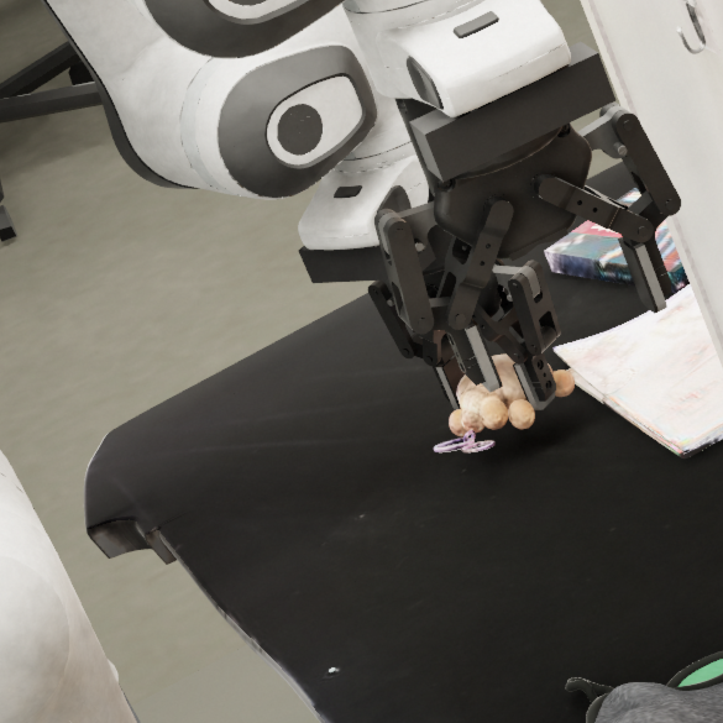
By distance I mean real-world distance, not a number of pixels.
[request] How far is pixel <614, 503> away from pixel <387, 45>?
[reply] 0.69 m.
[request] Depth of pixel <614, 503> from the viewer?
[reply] 2.28 m.
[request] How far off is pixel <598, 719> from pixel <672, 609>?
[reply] 0.14 m.
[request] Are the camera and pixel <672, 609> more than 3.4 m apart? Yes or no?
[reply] No.
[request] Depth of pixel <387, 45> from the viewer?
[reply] 1.65 m.
